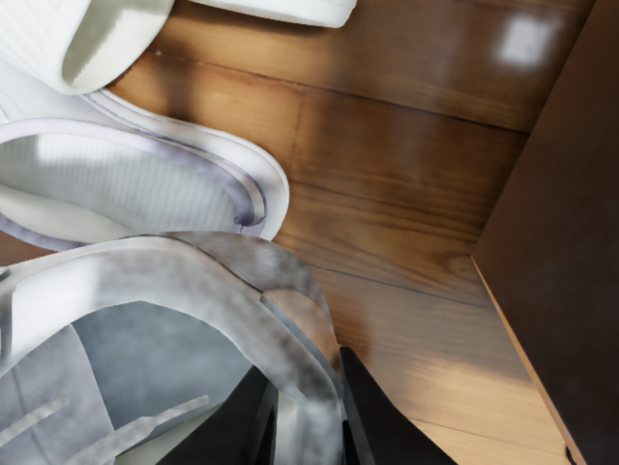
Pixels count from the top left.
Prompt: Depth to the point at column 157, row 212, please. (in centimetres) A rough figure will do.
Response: 26 centimetres

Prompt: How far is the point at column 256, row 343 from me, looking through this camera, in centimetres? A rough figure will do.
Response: 8 centimetres

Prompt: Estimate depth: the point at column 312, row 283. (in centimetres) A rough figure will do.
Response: 12 centimetres

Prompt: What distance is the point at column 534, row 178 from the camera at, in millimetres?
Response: 207 millimetres

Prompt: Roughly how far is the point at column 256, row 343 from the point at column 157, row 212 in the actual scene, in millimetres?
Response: 206 millimetres

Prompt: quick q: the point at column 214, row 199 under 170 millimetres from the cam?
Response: nope

